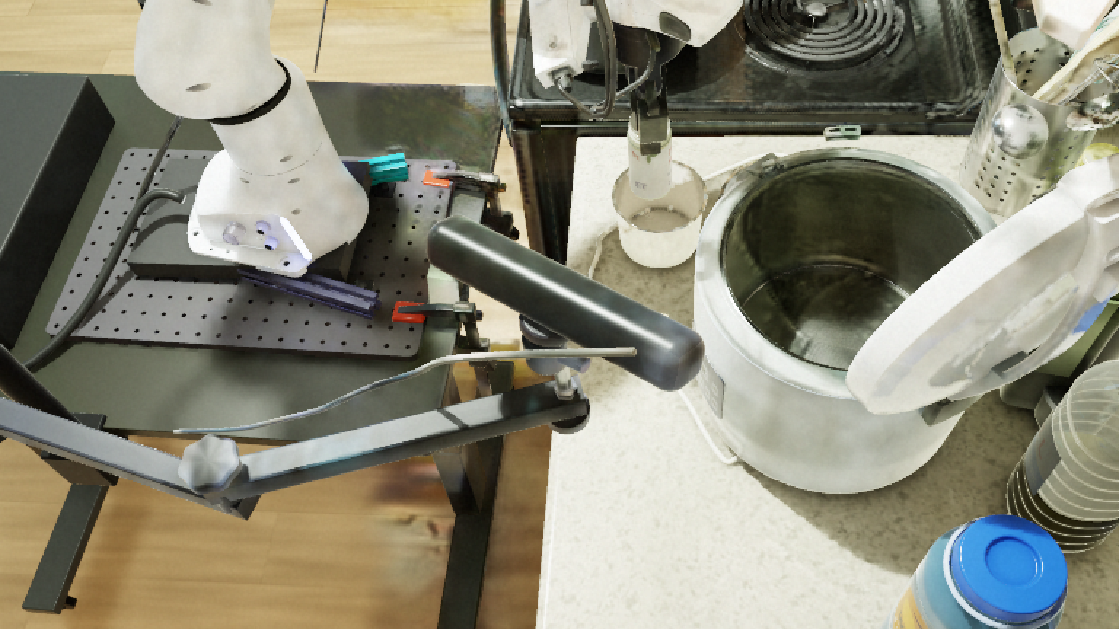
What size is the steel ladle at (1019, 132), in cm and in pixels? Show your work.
Real size: about 5.5 cm
Edges: (1019, 103), (1019, 158)
Size in pixels = 158 - 103 = 55 px
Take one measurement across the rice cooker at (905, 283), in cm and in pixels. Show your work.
Real size: about 30.2 cm
Edges: (901, 478), (908, 159)
Size in pixels = sqrt((908 - 901)^2 + (478 - 159)^2) = 319 px
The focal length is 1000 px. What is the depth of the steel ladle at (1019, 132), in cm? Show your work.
Distance = focal length * real size / size in pixels = 1000 * 5.5 / 55 = 100.0 cm
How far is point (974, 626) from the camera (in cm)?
67.0
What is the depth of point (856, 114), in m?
1.212
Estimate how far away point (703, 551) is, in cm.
96.3
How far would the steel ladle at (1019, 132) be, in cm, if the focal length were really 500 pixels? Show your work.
Distance = focal length * real size / size in pixels = 500 * 5.5 / 55 = 50.0 cm
